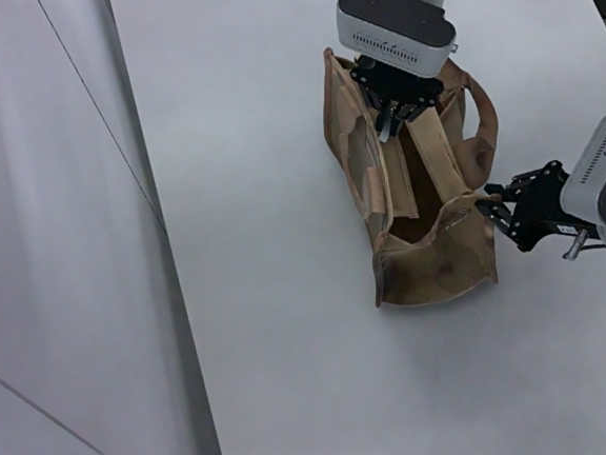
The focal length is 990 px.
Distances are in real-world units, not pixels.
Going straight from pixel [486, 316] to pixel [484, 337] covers 2.5 centimetres.
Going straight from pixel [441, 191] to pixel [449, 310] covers 19.1 centimetres.
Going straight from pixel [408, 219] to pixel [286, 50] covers 29.3 centimetres.
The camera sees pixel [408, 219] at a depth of 115.4 centimetres.
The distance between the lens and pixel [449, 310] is 113.1 centimetres.
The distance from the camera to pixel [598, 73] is 123.4 centimetres.
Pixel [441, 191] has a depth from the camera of 99.4 centimetres.
